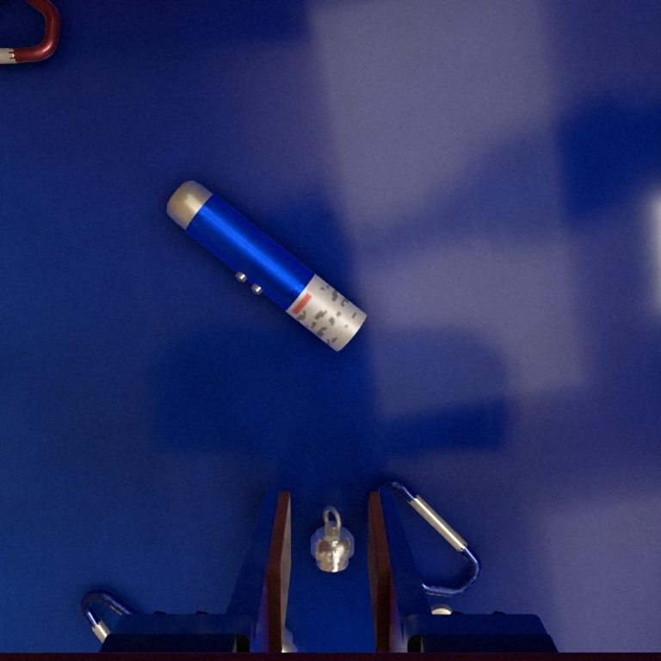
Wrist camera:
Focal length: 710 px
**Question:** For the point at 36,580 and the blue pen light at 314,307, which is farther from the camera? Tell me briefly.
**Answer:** Probably the point at 36,580.

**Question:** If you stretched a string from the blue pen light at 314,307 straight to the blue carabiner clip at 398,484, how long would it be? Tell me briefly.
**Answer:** Best guess: 62 mm.

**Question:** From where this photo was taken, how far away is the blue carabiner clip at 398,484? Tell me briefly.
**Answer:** 214 mm, roughly.

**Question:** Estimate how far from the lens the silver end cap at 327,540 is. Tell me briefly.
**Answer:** Its depth is about 210 mm.

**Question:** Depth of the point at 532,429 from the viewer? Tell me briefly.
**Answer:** It's roughly 214 mm from the lens.

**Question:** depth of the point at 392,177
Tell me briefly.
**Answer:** Close to 199 mm.

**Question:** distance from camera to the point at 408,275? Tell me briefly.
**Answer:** 204 mm, roughly.

